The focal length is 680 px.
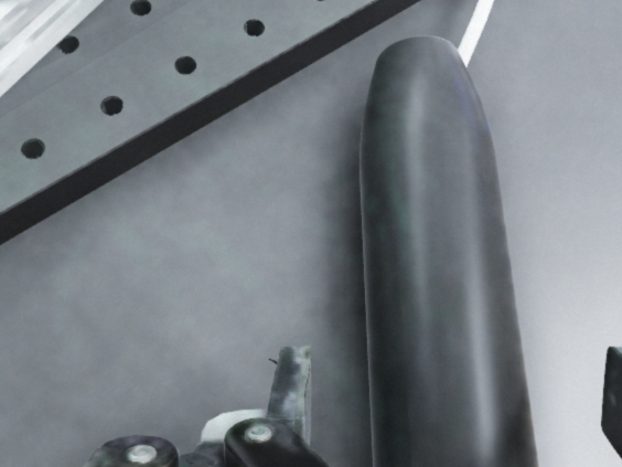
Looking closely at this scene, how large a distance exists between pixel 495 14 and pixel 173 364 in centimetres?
16.4

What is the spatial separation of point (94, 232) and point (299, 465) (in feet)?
0.396

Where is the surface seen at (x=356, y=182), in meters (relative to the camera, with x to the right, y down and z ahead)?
(0.014, -0.016, 0.216)

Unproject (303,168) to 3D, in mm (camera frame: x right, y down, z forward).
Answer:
(-2, -21, 216)

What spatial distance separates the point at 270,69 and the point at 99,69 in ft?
0.170

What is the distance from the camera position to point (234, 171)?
0.700 feet

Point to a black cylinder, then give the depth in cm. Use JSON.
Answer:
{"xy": [435, 338], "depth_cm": 16.1}

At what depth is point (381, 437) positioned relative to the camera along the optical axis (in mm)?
164

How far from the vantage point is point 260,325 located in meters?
0.197

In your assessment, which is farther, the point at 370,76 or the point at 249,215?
the point at 370,76

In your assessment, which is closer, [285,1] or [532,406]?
[532,406]

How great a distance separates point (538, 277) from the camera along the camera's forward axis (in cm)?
21.0

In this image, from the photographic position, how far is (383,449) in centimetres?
16.2

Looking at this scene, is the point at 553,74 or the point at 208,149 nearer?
the point at 208,149

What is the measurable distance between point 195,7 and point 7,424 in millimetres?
133

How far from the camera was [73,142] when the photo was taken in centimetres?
19.4

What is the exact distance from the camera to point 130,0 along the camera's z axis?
213 mm

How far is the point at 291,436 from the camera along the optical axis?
0.114 m
